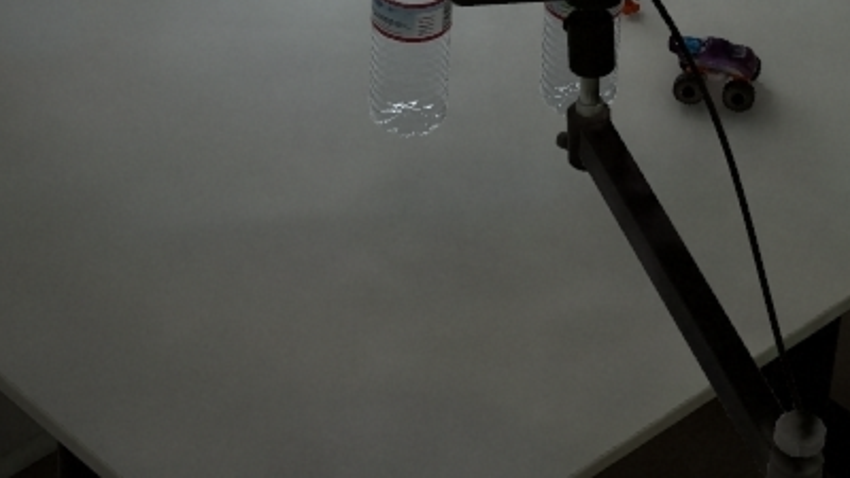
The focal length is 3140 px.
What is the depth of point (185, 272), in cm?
235.4
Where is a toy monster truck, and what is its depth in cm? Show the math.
Location: (732, 60)
Endpoints: (706, 78), (749, 46)
Apparent size = sqrt((749 - 706)**2 + (78 - 46)**2) = 54 px
True size ~ 4.3 cm
Depth = focal length * true size / apparent size = 3140 * 4.3 / 54 = 250.0 cm
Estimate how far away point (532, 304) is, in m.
2.35
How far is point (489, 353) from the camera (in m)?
2.31
